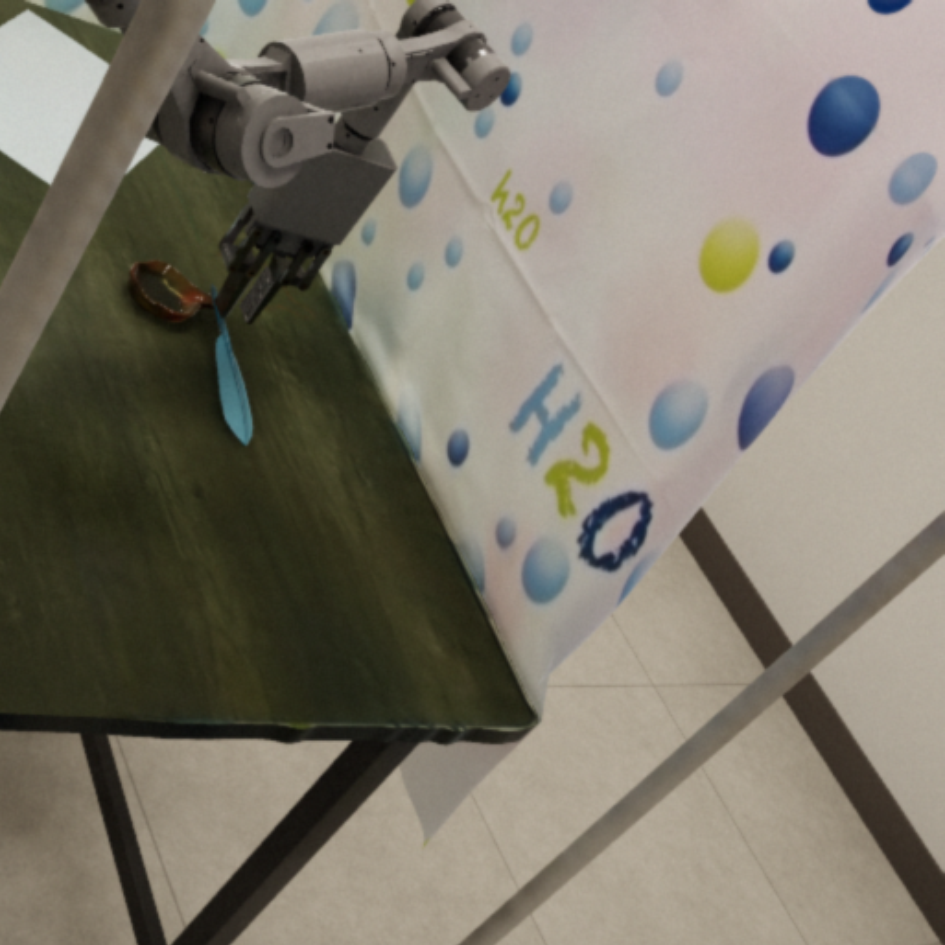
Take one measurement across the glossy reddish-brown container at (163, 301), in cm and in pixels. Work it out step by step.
Actual size ≈ 7.3 cm
Edge pixels: (130, 267), (193, 314)
Apparent size = √((193 − 130)² + (314 − 267)²) = 79 px
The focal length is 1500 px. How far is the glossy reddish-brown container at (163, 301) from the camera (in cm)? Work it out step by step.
Distance = focal length × actual size ÷ apparent size = 1500 × 7.3 ÷ 79 = 138.6 cm
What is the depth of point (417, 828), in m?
2.260
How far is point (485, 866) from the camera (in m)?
2.284
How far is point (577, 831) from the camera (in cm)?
245.4
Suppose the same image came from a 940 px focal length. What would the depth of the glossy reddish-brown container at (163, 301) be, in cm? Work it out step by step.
Distance = focal length × actual size ÷ apparent size = 940 × 7.3 ÷ 79 = 86.9 cm
